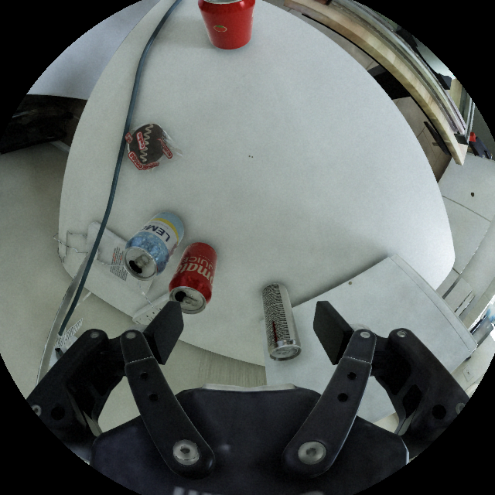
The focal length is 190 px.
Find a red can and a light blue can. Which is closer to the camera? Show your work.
Red can: at (201, 267), depth ≈ 26.5 cm
Light blue can: at (158, 244), depth ≈ 22.0 cm
Depths: 22.0 < 26.5
Closer to the camera: light blue can
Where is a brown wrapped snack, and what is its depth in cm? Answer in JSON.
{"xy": [151, 149], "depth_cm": 21.6}
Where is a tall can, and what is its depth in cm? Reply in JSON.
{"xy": [285, 334], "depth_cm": 26.9}
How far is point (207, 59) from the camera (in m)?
0.176
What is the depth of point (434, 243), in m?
0.354
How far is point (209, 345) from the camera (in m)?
0.504
